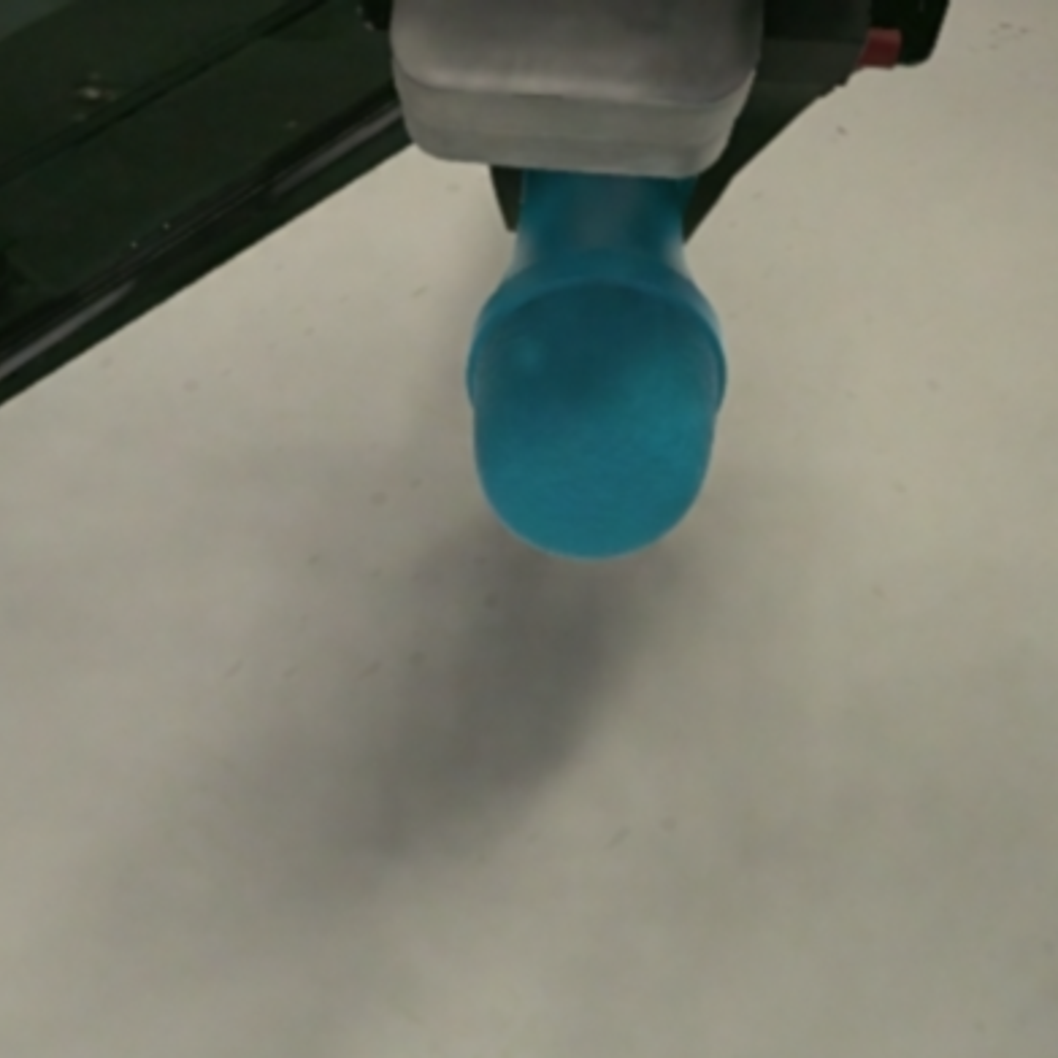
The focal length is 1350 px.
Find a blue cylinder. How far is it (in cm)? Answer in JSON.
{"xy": [575, 401], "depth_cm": 23.2}
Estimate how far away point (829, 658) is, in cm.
32.0
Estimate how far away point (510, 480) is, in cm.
24.2
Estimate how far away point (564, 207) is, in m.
0.277
